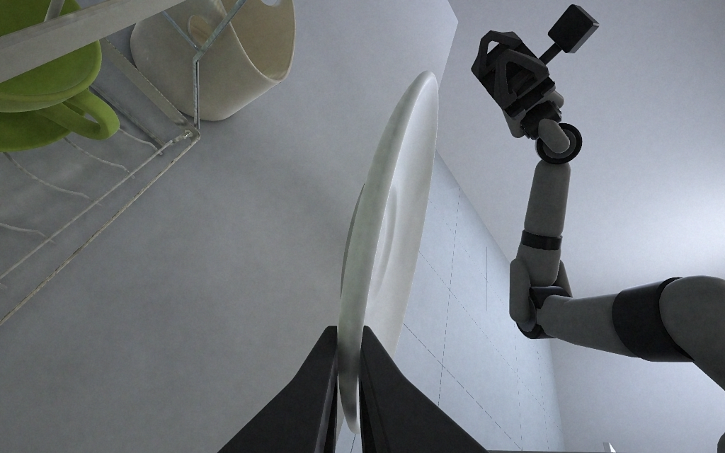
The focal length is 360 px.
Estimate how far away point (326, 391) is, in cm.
7.0
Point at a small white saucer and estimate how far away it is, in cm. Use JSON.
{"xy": [386, 275], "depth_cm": 18.0}
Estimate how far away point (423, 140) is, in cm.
17.3
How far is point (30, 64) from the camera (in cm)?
7.9
